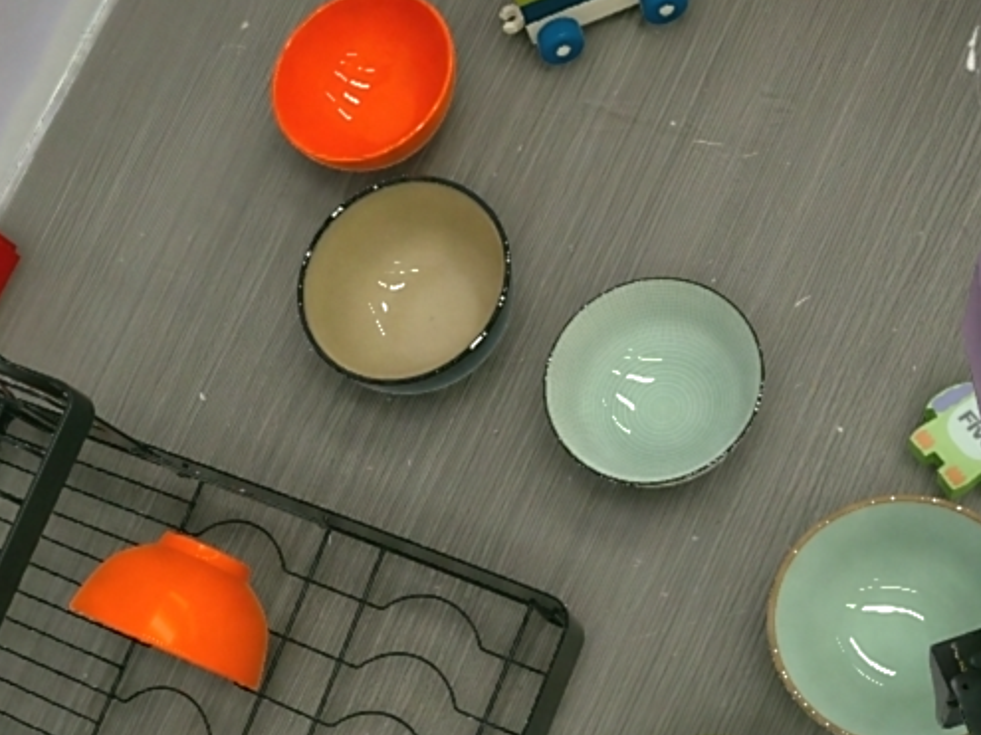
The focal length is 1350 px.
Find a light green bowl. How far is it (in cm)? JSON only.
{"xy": [684, 371], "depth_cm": 73.6}
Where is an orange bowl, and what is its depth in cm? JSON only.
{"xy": [161, 609], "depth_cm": 68.9}
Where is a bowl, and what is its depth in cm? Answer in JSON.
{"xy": [423, 284], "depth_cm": 80.0}
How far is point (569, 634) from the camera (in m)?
0.672
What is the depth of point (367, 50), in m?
0.836
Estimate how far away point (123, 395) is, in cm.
86.1
